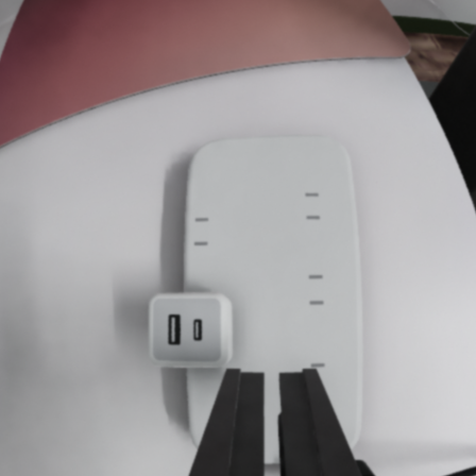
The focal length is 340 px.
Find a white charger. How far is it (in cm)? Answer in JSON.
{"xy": [197, 341], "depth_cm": 13.5}
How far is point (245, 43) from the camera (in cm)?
22.2
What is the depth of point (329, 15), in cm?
23.0
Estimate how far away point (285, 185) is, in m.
0.171
